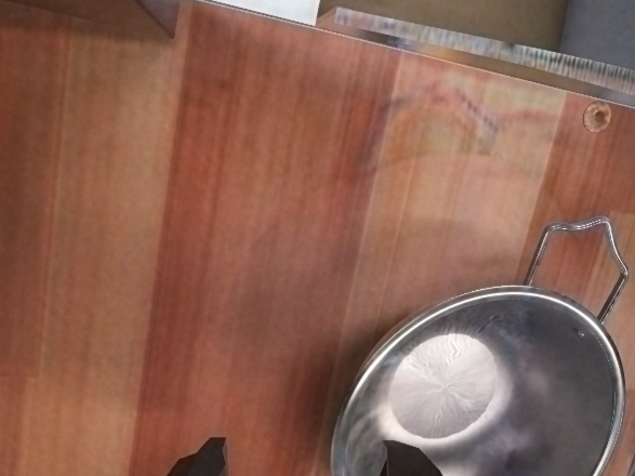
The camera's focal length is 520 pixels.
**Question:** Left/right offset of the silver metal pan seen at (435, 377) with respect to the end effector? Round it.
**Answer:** Right 4 cm

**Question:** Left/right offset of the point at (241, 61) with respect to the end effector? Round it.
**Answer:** Left 2 cm

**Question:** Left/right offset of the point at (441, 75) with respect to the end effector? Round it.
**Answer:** Right 4 cm

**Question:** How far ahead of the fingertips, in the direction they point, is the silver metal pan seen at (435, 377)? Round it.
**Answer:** 5 cm

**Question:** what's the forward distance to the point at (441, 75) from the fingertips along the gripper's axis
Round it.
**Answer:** 5 cm

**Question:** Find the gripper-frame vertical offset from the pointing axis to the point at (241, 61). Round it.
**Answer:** Up 10 cm

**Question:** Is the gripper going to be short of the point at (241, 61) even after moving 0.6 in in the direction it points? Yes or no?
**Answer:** Yes

